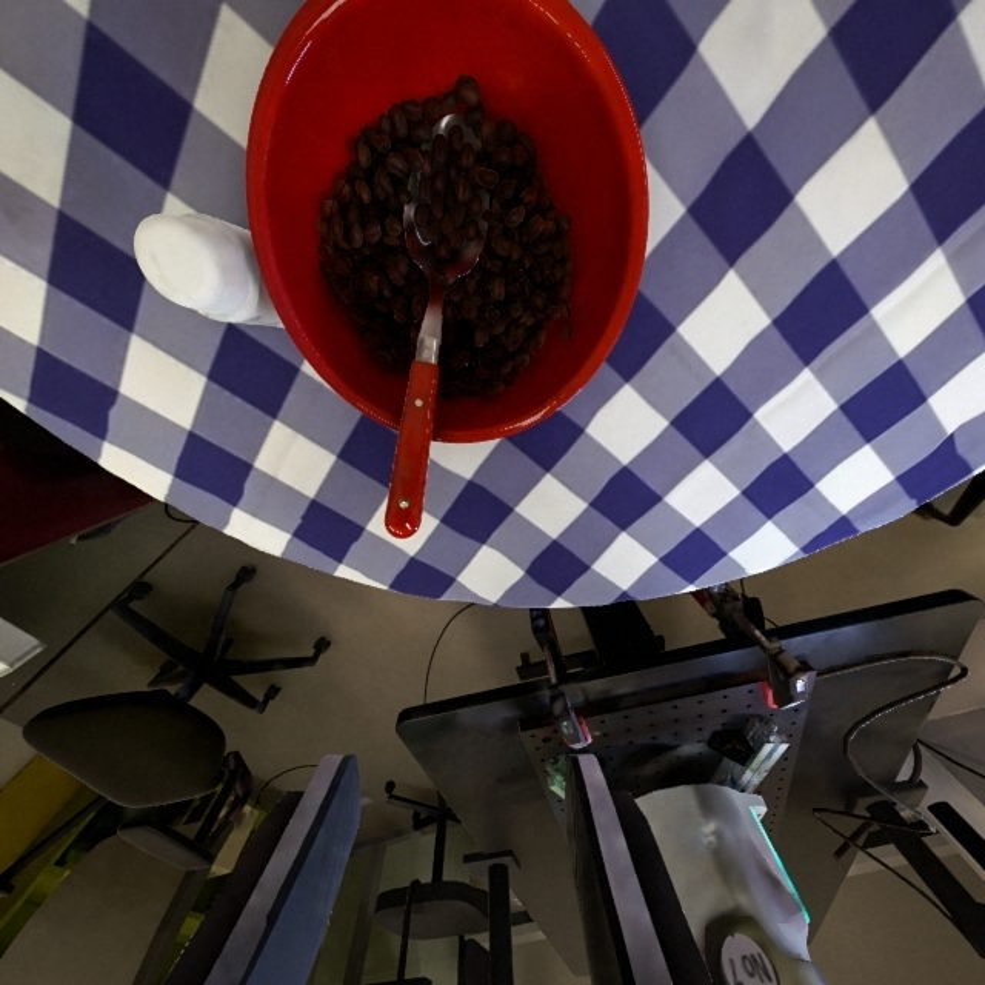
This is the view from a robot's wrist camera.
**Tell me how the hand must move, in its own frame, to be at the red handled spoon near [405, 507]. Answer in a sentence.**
The hand-frame displacement from the fingertips to the red handled spoon near [405, 507] is 3.4 centimetres to the left, 4.9 centimetres up and 8.4 centimetres forward.

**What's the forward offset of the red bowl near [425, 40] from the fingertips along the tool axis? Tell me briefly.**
About 7.8 centimetres.

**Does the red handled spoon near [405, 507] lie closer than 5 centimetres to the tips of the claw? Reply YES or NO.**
NO

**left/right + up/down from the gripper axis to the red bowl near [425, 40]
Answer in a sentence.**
The sideways and vertical offset from the gripper's axis to the red bowl near [425, 40] is 1.8 centimetres to the left and 22.8 centimetres up.

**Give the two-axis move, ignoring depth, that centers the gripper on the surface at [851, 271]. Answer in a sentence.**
Move the gripper 21.8 centimetres to the right and 17.8 centimetres up.

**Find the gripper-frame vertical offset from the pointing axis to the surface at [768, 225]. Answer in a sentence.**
The up/down move of the end effector in its own frame that lines it up with the surface at [768, 225] is 19.8 centimetres up.

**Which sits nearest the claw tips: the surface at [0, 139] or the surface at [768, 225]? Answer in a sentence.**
It would be the surface at [768, 225].

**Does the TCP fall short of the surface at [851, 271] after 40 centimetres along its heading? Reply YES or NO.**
NO

